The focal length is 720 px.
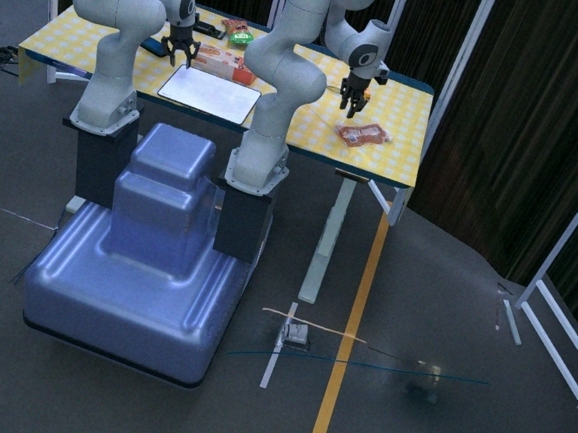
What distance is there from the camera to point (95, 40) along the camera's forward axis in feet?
8.325

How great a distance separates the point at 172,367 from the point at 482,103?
1541mm

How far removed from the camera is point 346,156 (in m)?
2.375

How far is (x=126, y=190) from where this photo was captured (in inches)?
83.11

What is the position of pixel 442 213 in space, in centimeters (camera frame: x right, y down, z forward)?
(66.6, -1.1, 314.0)

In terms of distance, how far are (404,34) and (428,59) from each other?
21.7cm

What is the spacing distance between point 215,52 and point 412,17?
0.970m

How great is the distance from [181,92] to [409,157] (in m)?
0.804

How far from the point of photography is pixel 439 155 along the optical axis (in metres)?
3.016

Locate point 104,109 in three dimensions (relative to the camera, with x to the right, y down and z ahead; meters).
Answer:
(-0.539, -0.314, 2.115)

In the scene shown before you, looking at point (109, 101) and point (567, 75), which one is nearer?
point (109, 101)

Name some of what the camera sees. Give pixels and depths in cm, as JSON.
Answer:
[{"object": "whiteboard", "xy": [233, 103], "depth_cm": 244.3}, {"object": "black folded stand", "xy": [209, 29], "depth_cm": 275.1}, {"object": "brown packet", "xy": [350, 138], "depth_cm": 243.7}]

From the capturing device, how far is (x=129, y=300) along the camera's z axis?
2181mm

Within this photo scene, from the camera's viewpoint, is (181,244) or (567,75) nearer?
(181,244)

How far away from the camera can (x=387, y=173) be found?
236.0 cm

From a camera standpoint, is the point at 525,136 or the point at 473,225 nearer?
the point at 525,136

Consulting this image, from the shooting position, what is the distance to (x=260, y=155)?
208.6 cm

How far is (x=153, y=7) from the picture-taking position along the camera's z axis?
1995 millimetres
